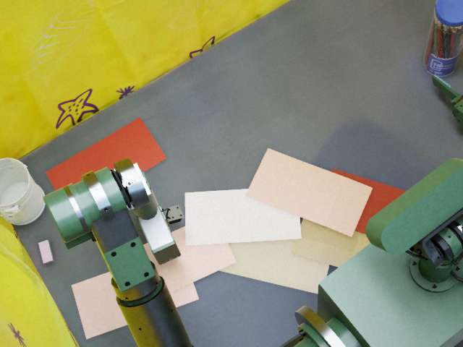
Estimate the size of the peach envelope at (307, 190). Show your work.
Real span ≈ 21.8 cm
Edge pixels: (256, 171), (362, 212)
Apparent span = √((362 - 256)² + (212 - 171)²) = 114 px
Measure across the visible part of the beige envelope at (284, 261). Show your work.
Real span ≈ 18.6 cm
Edge pixels: (230, 249), (327, 271)
Apparent span = √((327 - 230)² + (271 - 249)²) = 99 px
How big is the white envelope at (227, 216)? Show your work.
Real span ≈ 19.9 cm
Edge pixels: (185, 219), (289, 213)
Apparent span = √((289 - 185)² + (219 - 213)²) = 104 px
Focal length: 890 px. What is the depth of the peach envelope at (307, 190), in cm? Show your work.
Depth = focal length × real span / apparent span = 890 × 21.8 / 114 = 170.2 cm
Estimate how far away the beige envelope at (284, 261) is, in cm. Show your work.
Depth = focal length × real span / apparent span = 890 × 18.6 / 99 = 167.2 cm
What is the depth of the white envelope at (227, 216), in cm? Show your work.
Depth = focal length × real span / apparent span = 890 × 19.9 / 104 = 170.3 cm
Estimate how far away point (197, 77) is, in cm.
182.9
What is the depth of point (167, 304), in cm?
114.3
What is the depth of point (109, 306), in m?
1.659
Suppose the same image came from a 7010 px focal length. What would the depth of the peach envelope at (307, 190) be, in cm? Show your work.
Depth = focal length × real span / apparent span = 7010 × 21.8 / 114 = 1340.5 cm
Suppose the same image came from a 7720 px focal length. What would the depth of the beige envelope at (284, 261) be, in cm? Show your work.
Depth = focal length × real span / apparent span = 7720 × 18.6 / 99 = 1450.4 cm
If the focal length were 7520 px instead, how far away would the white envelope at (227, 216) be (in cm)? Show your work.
Depth = focal length × real span / apparent span = 7520 × 19.9 / 104 = 1438.9 cm
